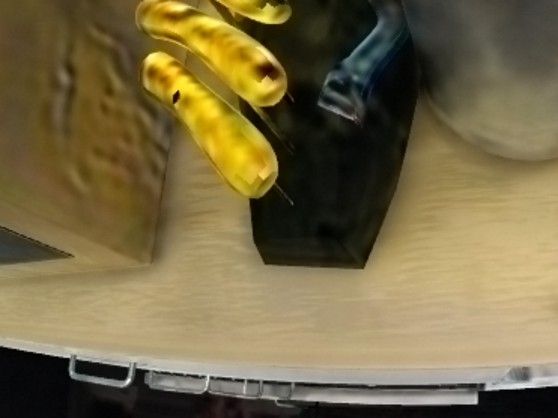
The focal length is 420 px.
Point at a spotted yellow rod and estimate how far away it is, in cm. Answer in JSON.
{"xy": [232, 130], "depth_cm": 10.6}
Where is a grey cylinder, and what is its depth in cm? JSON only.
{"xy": [497, 0], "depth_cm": 9.3}
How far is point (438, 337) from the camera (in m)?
0.167
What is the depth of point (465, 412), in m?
0.838
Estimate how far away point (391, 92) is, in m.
0.185
